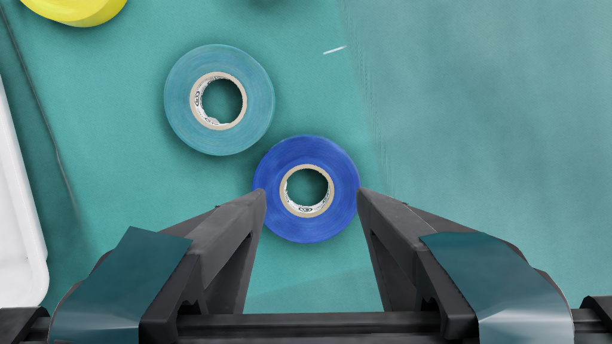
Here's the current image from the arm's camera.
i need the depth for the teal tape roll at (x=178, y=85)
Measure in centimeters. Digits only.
25.0
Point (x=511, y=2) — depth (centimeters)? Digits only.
27.7
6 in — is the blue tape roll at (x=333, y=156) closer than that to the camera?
nope
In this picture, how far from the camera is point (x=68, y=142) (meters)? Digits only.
0.276
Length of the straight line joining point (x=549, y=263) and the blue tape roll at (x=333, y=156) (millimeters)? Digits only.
207
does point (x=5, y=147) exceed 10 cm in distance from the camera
yep
